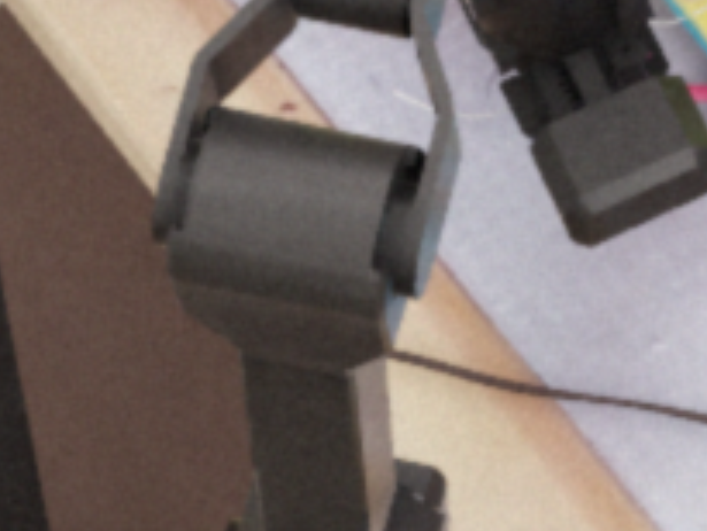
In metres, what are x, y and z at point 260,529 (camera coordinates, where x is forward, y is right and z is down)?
(1.734, -0.032, 0.090)

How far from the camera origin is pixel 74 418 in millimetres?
2807

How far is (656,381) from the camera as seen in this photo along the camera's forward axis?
195.6 centimetres

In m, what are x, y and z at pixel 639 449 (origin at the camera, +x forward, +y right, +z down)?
(1.941, 0.109, 0.070)

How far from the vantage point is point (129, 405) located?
2810 mm

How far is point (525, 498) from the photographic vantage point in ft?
6.346

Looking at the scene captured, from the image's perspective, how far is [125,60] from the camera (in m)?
2.044

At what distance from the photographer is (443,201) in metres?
1.552

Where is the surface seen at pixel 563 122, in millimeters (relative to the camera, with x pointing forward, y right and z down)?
(1844, 76, -52)

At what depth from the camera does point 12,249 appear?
112.78 inches

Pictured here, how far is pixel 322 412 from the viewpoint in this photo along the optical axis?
1.621 meters

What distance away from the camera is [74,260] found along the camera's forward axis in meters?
2.859
